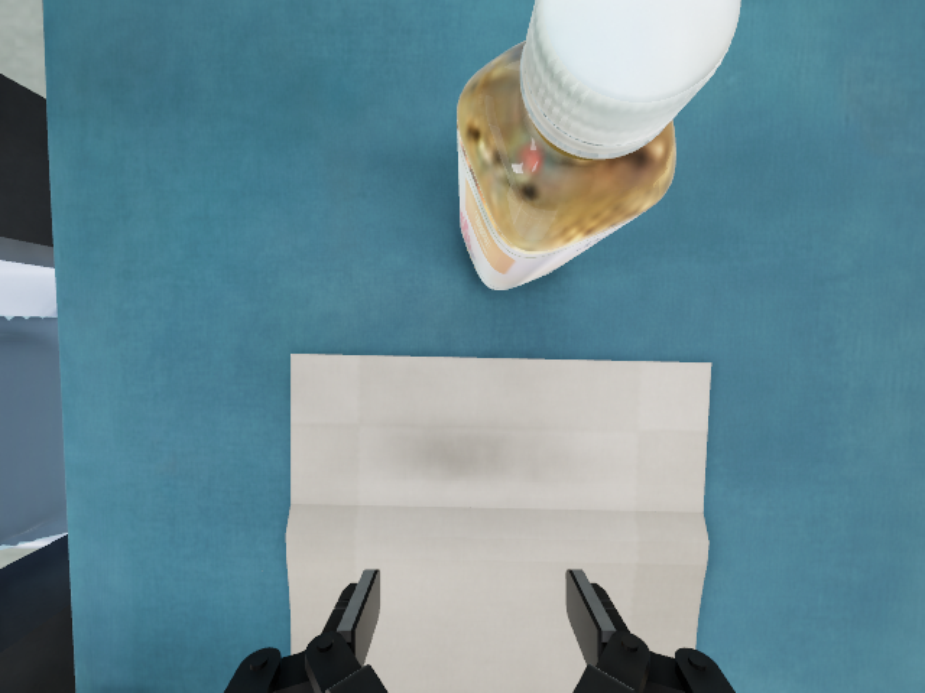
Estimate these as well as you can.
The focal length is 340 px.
Prompt: Figure out if the end effector must move up or down in its own image frame to point at pixel (607, 306).
Response: up

Prompt: Could you say whether pixel (153, 547) or pixel (906, 607) is closer to the end effector tips?
Response: pixel (153, 547)

Prompt: How much further along its pointing direction must the tool tip go to reach the level of pixel (607, 306), in centimeters? Just the number.
Response: 7.9

Prompt: right shift needed to reach pixel (607, 306)? True or false?
Response: true

